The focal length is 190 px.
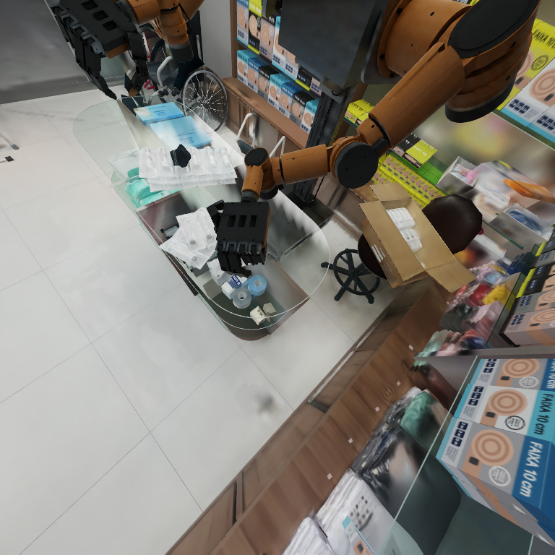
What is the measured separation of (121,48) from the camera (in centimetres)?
53.7

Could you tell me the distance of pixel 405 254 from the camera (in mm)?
993

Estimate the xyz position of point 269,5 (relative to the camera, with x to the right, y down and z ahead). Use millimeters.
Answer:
(-30, -971, 669)

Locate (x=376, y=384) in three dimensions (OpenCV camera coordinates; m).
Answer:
(0.534, 0.576, 1.006)

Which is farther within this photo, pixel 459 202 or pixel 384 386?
pixel 459 202

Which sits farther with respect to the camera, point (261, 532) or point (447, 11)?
point (261, 532)

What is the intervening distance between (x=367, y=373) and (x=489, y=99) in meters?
1.10

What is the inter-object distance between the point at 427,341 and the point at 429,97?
49.29 inches

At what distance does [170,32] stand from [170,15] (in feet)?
0.12

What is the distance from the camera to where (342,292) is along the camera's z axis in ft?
5.29

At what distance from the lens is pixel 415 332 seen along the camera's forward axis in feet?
3.85

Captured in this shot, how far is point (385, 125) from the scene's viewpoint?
42.9 centimetres

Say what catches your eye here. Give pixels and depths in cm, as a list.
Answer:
- brown cardboard box [402,265]: 96.0 cm

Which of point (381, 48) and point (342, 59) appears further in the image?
point (342, 59)

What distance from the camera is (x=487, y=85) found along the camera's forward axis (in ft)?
1.31

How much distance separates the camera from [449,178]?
1264 millimetres

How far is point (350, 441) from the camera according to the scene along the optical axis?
0.88 meters

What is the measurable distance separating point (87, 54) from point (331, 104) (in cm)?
92.6
